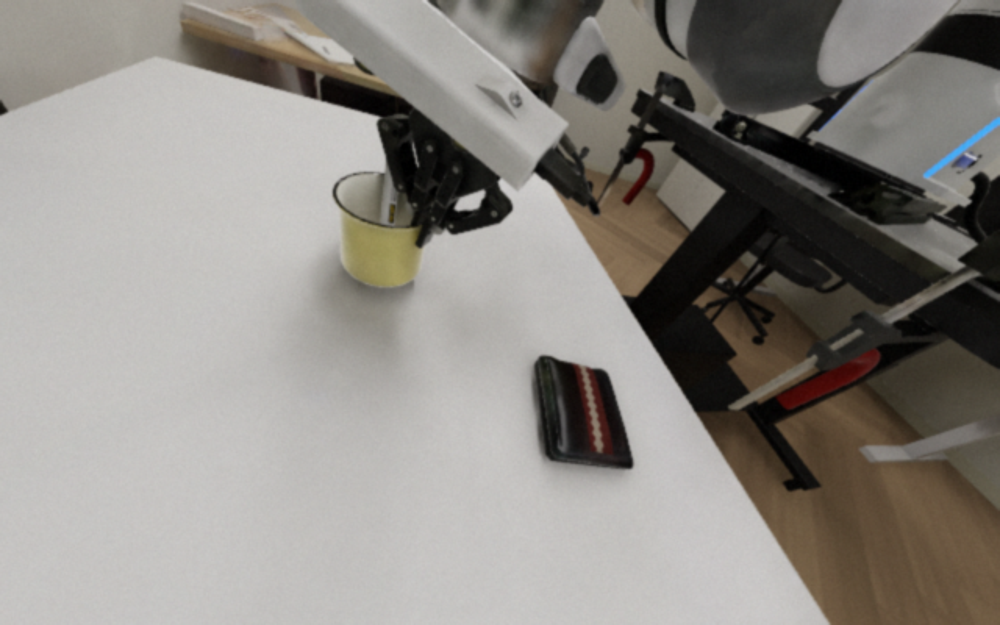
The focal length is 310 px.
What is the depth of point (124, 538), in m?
0.174
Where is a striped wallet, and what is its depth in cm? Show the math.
Location: (585, 424)
Edge pixels: (576, 364), (590, 465)
Span in the image = √((590 − 576)² + (465 − 364)²) = 102 px
Physical span ≈ 9.7 cm
Depth = focal length × physical span ÷ span in the image = 310 × 9.7 ÷ 102 = 29.5 cm
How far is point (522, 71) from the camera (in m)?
0.177
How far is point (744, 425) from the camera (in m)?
1.436
